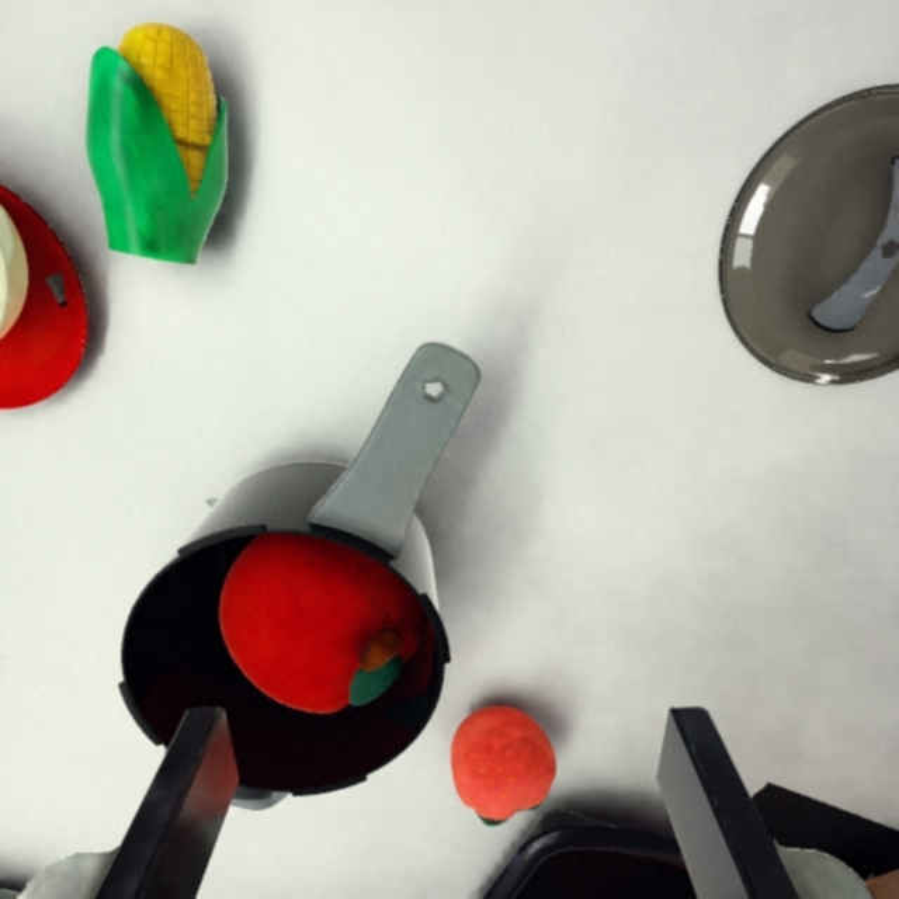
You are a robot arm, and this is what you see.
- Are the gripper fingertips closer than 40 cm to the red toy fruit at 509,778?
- yes
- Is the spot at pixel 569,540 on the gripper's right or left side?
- right
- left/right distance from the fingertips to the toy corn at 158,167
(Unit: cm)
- 9.5 cm to the left
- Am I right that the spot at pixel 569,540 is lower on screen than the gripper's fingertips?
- no
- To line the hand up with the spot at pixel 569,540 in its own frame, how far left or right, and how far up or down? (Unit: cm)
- 5.9 cm to the right; 5.9 cm down
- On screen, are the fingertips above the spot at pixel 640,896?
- yes
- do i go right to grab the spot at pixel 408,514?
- no
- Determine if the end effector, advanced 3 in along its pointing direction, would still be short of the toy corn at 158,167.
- yes
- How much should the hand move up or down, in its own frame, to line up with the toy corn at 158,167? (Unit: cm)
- 10.6 cm up
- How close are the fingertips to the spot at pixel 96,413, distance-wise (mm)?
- 222 mm
